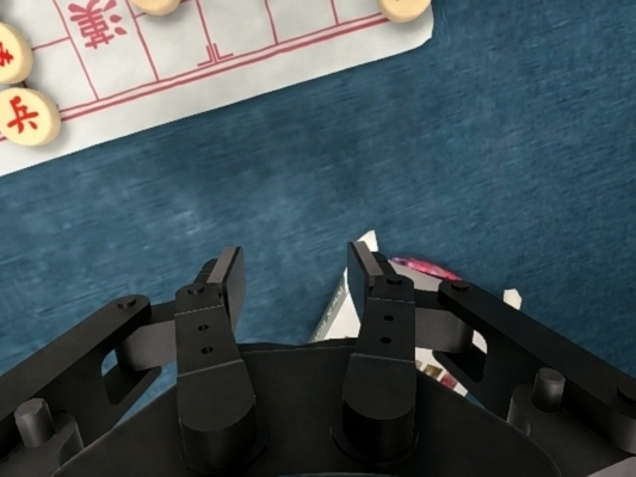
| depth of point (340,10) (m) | 0.17 |
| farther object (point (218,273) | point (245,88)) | point (245,88) |
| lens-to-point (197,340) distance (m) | 0.08 |
